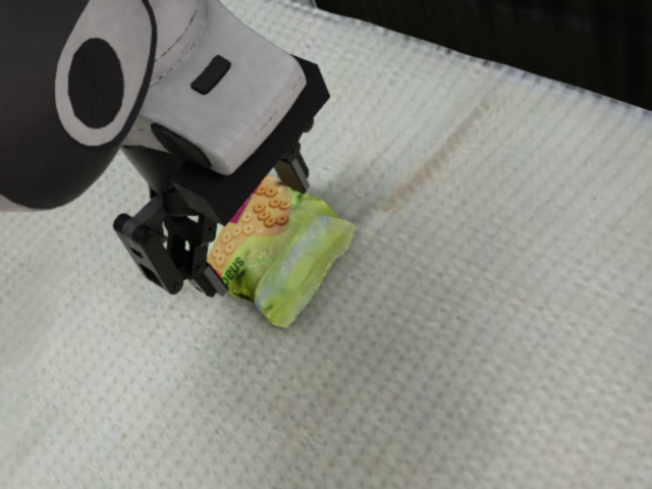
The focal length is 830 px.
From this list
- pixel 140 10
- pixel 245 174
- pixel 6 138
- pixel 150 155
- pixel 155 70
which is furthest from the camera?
pixel 150 155

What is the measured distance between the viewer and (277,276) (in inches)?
21.57

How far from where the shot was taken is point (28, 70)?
0.900 feet

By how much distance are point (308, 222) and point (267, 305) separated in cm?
6.3

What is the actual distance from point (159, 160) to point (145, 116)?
0.192 feet

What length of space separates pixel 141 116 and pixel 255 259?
19.7 centimetres

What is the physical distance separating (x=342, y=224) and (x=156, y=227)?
13.1 centimetres

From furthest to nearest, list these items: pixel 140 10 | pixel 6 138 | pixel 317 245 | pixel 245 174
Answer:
pixel 317 245 → pixel 245 174 → pixel 140 10 → pixel 6 138

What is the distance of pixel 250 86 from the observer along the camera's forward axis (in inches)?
15.12

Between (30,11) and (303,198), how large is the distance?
1.049ft

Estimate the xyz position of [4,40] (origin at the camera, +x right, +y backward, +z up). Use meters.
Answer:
(-0.105, -0.271, 0.067)

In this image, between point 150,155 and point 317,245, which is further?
point 317,245

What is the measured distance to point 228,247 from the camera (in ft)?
1.904

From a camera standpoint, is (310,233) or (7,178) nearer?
(7,178)

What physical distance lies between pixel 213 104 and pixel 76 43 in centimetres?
9.9

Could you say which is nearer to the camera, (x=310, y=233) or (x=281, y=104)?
(x=281, y=104)

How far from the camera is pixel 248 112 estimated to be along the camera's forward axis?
1.246 feet

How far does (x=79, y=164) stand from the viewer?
11.93 inches

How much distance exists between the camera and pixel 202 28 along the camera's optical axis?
0.395 m

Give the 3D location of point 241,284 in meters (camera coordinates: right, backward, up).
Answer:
(-0.057, -0.567, -0.027)

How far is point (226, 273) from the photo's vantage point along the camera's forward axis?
0.574 m

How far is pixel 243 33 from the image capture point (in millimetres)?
396

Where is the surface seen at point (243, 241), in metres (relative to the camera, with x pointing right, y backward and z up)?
(-0.057, -0.575, 0.002)
